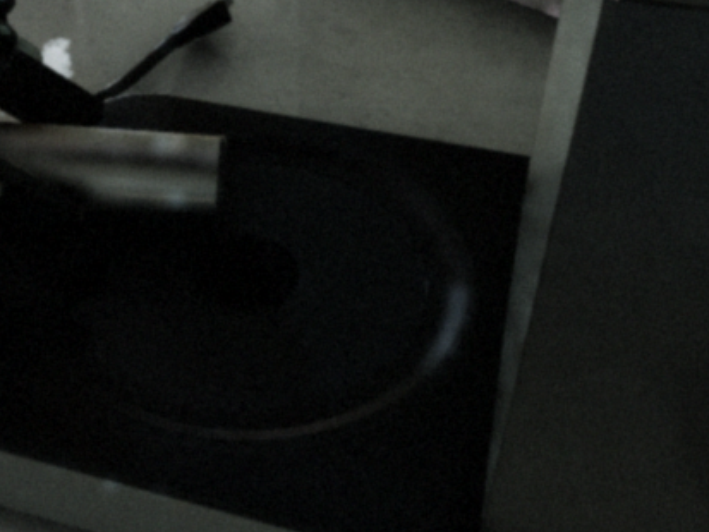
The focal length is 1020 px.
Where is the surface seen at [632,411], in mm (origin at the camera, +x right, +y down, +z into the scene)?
(55, 28, 221)

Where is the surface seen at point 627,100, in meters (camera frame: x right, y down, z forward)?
(0.044, -0.028, 0.173)

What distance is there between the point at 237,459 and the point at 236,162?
13.4cm

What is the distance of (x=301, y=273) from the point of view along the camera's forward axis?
0.336 m

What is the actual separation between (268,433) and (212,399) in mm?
20

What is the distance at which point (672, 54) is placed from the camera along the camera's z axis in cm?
16.6

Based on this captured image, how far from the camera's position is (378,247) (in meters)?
0.346

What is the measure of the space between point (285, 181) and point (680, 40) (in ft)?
0.717

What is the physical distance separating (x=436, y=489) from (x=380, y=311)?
67 mm

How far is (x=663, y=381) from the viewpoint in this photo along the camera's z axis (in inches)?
8.40

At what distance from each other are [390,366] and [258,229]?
73 millimetres

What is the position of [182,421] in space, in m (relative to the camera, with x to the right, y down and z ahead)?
(-0.048, 0.043, 0.287)

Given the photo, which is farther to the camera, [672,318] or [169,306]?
[169,306]

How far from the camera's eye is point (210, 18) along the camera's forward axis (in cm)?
48.3

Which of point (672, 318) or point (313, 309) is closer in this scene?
point (672, 318)

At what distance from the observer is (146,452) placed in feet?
0.903

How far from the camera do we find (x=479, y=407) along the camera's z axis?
296 millimetres

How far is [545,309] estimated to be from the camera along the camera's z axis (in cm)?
20.7

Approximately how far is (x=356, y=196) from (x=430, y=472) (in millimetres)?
117

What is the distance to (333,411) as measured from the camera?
29.4cm
